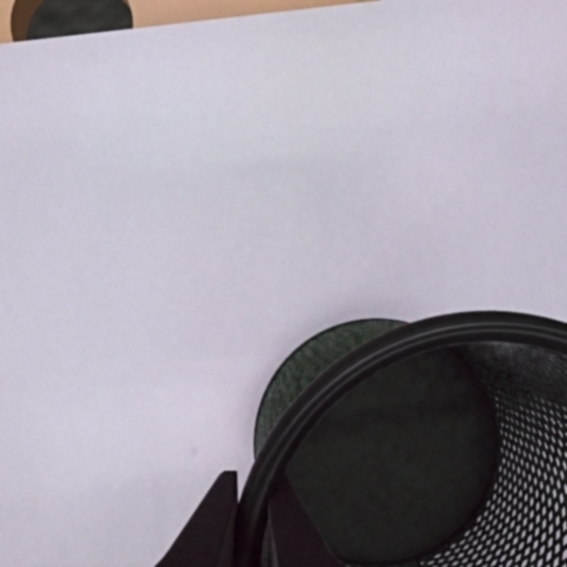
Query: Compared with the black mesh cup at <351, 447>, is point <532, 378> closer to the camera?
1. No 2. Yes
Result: 2
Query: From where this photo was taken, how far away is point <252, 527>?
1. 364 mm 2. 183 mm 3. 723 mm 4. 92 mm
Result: 4
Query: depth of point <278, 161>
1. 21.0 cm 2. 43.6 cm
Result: 1
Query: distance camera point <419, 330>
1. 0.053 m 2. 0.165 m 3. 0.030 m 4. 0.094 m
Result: 4
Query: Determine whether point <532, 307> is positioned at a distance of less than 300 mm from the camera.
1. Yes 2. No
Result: 1
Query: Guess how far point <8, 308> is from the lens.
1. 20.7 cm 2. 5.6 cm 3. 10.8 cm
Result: 1
